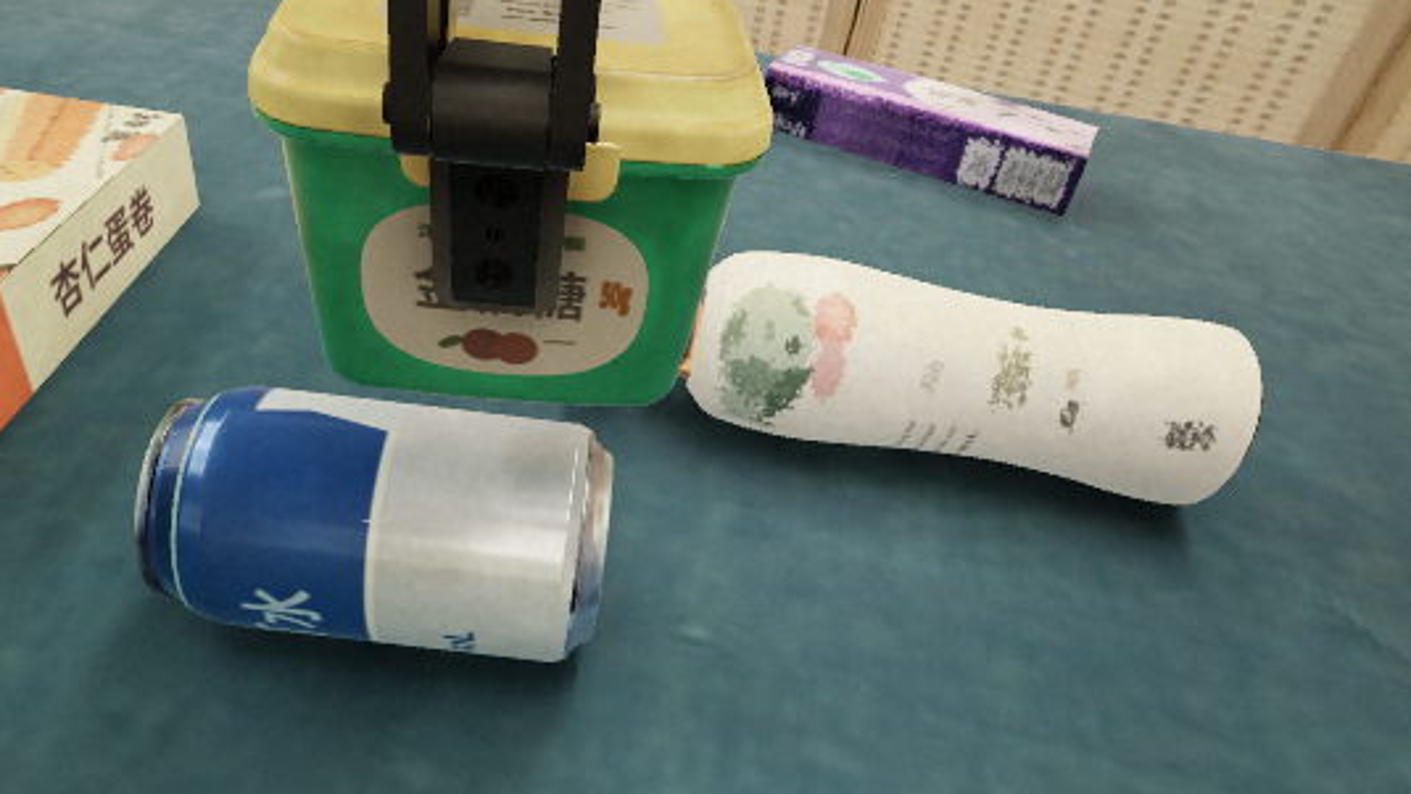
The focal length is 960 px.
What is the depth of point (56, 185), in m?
0.360
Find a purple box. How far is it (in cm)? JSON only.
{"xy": [958, 127], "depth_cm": 53.3}
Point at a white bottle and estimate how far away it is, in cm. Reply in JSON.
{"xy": [1101, 412], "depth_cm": 31.5}
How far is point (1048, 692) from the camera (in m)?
0.283
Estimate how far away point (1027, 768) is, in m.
0.262
